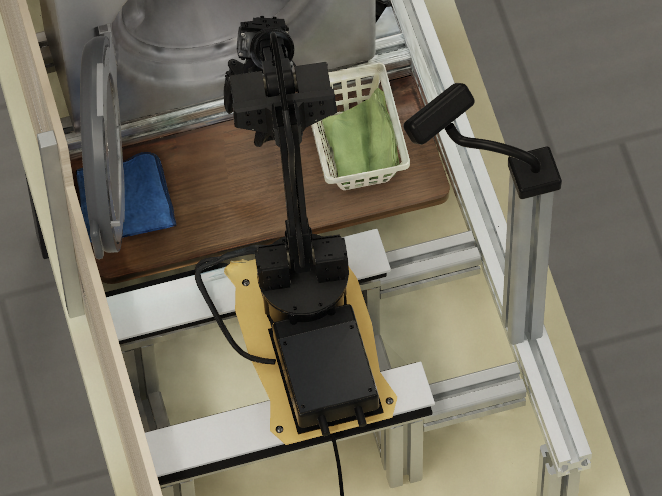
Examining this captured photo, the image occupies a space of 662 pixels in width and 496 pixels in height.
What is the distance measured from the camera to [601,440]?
4.155m

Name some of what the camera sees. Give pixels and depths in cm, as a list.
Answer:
- white basket [357,71]: 418.5 cm
- washing machine door [92,98]: 385.7 cm

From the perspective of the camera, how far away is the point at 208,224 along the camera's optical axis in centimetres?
415.5

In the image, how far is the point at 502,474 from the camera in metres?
4.136

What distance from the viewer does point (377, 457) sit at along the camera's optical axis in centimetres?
414.9

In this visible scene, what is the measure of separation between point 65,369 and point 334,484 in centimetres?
96.1

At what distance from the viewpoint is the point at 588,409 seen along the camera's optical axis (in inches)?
164.36

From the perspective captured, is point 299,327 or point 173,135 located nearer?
point 299,327

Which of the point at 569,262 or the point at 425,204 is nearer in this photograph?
the point at 425,204

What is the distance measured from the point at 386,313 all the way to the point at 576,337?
833 mm

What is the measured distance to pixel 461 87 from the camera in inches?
146.30

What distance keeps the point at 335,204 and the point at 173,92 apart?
0.226m

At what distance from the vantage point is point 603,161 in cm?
516.1

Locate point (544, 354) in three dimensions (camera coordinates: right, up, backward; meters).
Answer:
(0.238, -0.119, -4.027)

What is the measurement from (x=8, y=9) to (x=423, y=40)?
1.601 feet

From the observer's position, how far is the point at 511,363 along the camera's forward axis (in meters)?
4.022

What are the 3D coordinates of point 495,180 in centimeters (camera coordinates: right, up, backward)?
(19.7, 8.1, -432.5)

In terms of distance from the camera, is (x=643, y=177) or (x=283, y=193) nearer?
(x=283, y=193)
